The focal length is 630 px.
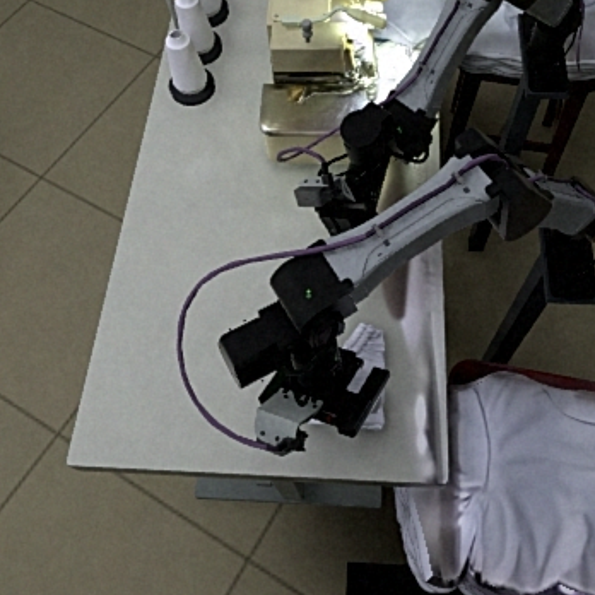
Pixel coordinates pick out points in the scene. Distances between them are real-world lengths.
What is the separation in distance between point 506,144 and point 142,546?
1.281 m

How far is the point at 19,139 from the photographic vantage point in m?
2.138

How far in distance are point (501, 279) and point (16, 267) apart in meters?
1.431

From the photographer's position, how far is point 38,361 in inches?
70.57

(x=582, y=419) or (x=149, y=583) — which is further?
(x=149, y=583)

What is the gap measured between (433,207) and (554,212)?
23.4 centimetres

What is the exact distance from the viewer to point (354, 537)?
5.010 feet

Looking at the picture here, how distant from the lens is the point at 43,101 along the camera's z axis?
2.202 meters

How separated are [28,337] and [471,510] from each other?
1378mm

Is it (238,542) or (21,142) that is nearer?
(238,542)

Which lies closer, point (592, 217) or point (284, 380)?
point (284, 380)

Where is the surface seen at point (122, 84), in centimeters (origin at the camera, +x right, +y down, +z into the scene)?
(-60.1, -74.0, 221.0)

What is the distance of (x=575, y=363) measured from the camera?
1660mm

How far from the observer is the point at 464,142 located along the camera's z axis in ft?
2.048

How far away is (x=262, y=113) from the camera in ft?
3.370

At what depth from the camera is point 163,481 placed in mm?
1624

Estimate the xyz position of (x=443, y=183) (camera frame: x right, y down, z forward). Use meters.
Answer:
(0.148, -0.114, 0.619)

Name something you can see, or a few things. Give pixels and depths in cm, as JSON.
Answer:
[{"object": "brown stool", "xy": [566, 110], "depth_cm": 158.7}, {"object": "cream overlock sewing machine", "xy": [312, 40], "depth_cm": 95.3}]
